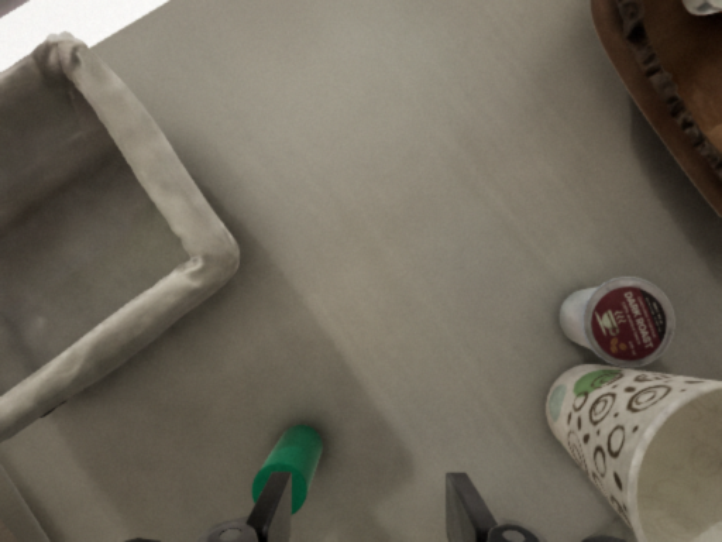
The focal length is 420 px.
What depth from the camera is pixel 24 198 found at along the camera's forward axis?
266 mm

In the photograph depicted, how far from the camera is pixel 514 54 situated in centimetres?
28.4

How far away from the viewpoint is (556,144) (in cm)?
28.1

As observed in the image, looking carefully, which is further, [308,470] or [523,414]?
[523,414]

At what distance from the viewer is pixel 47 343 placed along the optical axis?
0.907ft

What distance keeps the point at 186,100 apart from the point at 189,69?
2.2 cm

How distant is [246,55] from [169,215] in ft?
0.506

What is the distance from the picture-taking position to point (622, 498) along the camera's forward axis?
0.172m

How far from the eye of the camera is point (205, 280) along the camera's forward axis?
7.72 inches

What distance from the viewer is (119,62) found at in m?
0.293

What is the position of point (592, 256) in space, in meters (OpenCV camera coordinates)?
(0.154, -0.010, 0.277)

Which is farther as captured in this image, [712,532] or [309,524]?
[309,524]

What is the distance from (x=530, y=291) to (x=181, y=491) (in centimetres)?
26.8

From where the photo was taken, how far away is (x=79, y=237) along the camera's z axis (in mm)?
279

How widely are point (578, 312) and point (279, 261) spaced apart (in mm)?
189

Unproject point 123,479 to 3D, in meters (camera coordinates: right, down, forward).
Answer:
(-0.159, 0.140, 0.281)
